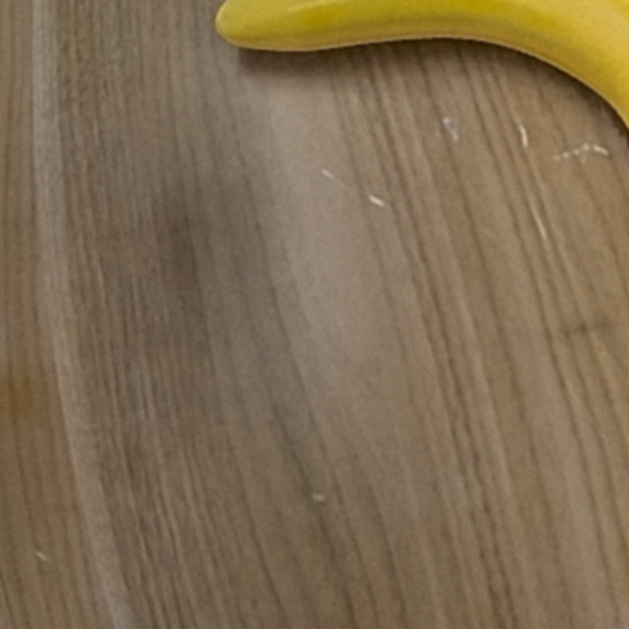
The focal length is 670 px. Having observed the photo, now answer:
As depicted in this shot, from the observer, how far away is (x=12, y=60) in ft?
0.773

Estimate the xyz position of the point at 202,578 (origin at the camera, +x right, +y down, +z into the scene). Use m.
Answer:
(-0.037, 0.083, 0.199)

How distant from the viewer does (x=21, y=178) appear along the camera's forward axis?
227 millimetres

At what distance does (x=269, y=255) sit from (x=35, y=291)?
0.084 m

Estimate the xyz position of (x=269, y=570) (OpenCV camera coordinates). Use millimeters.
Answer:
(-15, 79, 197)

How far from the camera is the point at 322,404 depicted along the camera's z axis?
0.202 m

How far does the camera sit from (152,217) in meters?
0.217

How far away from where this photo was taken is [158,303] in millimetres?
213

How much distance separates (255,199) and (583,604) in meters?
0.167

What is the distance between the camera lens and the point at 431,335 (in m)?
0.201

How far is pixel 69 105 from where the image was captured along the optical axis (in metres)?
0.228

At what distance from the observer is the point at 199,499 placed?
0.202m

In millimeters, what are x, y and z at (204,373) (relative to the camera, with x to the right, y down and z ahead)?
(-35, 18, 208)

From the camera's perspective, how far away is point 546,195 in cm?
20.2

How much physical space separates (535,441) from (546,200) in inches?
3.02
